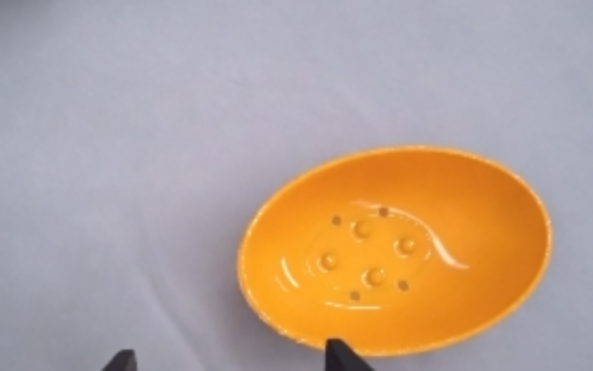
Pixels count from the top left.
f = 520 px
- pixel 517,9 to pixel 90,297 depth separation: 10.6 cm.
- distance camera to the orange bowl @ 422,254: 24.1 cm.
- pixel 300,164 vs pixel 285,264 depth delta: 4.0 cm.
- range to pixel 444,84: 29.4 cm.
